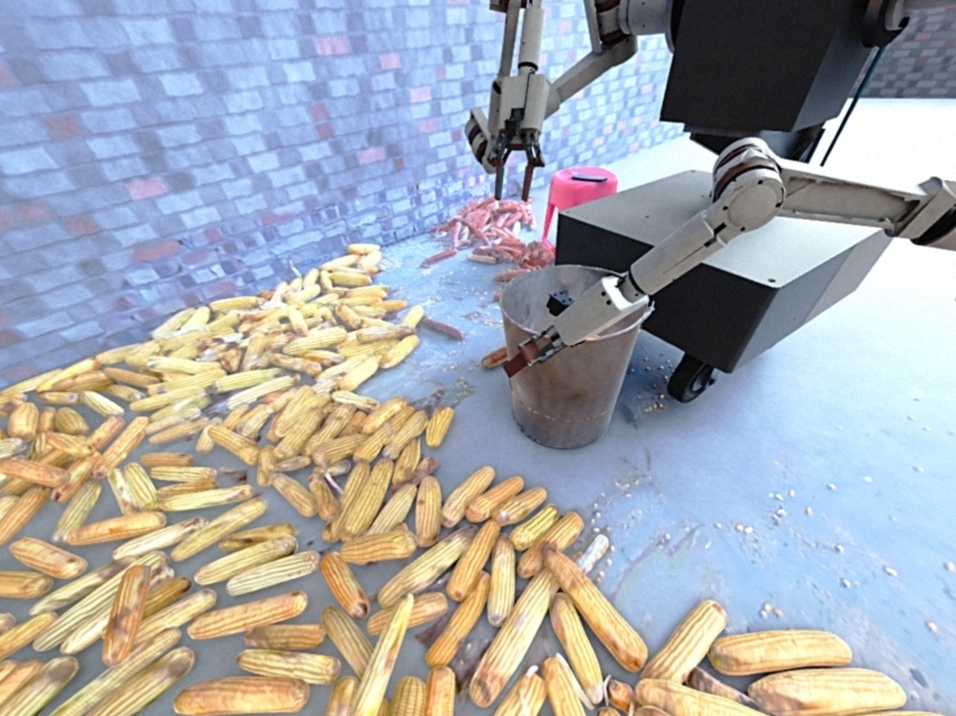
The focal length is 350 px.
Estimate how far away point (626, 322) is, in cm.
80.3
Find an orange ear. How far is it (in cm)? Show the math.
Position in the image: (459, 576)
Edge pixels: (449, 597), (496, 522)
Apparent span = sqrt((496 - 449)^2 + (597 - 522)^2) = 89 px
Physical span ≈ 16.5 cm
Distance from the camera = focal length * physical span / apparent span = 350 * 16.5 / 89 = 64.9 cm
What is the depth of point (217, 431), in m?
0.913
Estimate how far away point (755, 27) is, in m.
0.581
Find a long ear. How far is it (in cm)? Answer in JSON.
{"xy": [598, 616], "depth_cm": 58.0}
